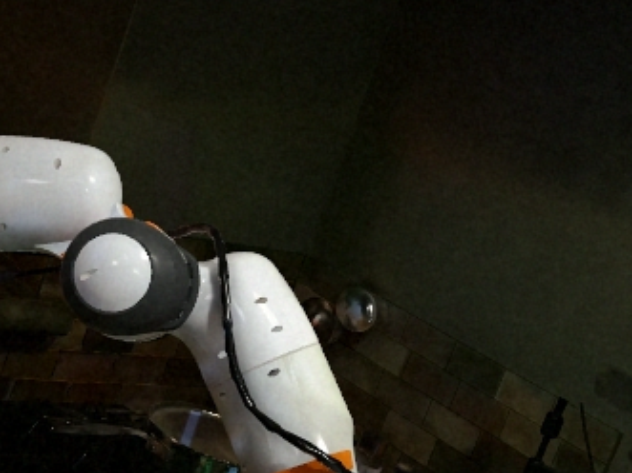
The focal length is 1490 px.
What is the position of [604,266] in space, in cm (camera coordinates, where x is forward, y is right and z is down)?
(208.7, 39.9, 4.1)

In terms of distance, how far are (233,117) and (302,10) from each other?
19.2 centimetres

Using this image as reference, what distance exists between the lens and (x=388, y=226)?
92.38 inches

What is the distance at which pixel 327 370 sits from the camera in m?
1.351

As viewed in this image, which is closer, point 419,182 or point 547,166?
point 547,166

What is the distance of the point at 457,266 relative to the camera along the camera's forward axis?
7.386 feet

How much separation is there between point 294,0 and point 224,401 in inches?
40.17

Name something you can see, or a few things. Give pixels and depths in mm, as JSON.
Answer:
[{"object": "shiny sphere", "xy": [352, 300], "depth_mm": 2303}]

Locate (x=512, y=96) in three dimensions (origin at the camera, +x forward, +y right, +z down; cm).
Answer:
(221.8, 29.0, -20.7)

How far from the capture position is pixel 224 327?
4.303 feet

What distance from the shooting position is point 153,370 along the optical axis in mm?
2297

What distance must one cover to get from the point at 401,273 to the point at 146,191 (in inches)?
16.93

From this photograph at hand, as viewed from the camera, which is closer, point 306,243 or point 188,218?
point 188,218

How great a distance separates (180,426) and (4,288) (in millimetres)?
336

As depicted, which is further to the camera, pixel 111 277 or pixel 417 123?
pixel 417 123

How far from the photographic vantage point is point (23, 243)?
1371mm

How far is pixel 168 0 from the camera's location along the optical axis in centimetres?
205.7

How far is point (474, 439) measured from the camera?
2.187 m
